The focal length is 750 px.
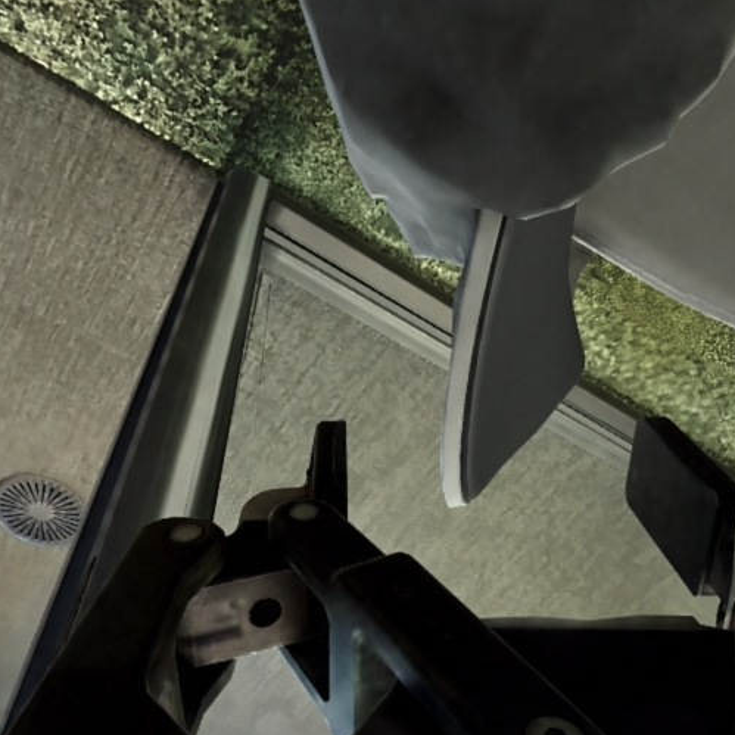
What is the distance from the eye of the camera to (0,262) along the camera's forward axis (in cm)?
136.8

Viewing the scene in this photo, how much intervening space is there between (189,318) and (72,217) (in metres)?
0.642

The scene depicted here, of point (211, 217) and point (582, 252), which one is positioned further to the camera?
point (211, 217)

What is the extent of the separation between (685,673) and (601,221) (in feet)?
1.707

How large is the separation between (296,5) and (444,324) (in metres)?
0.579

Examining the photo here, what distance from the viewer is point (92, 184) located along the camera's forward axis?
1.302m

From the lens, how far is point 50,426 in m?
1.561

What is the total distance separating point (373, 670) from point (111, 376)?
149.6 centimetres

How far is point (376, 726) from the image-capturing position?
0.268 feet

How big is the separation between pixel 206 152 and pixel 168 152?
0.064m

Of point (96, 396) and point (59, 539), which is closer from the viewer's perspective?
point (96, 396)

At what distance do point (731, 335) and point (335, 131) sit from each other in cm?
88.0

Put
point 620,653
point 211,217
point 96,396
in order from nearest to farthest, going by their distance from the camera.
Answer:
point 620,653 < point 211,217 < point 96,396

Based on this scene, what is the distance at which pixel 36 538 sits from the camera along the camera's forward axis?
5.639ft

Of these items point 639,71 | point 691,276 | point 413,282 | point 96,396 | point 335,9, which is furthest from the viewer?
point 96,396

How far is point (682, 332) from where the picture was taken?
4.949 feet

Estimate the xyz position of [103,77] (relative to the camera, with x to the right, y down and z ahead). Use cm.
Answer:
(-42.1, -46.2, 121.4)

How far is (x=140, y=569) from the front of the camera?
10.5cm

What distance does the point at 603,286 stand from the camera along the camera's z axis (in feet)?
4.751

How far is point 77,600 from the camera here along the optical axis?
1.619 feet

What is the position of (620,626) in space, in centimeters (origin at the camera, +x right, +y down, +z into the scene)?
(3.4, 3.5, 9.9)

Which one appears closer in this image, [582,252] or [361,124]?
[361,124]

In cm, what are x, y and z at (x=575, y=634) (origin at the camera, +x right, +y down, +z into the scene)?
(2.7, 3.5, 9.6)
